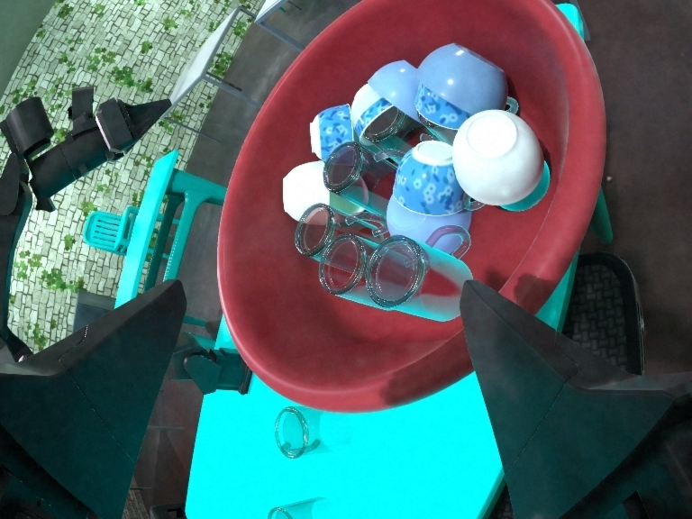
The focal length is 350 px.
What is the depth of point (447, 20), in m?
0.288
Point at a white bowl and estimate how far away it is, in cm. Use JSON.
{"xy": [514, 155], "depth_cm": 23.3}
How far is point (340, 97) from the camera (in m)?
0.432
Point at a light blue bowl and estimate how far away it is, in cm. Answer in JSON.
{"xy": [444, 67], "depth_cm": 26.5}
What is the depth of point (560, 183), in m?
0.143
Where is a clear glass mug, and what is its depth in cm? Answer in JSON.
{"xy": [416, 287], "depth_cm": 26.4}
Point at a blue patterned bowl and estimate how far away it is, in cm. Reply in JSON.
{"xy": [436, 183], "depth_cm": 30.2}
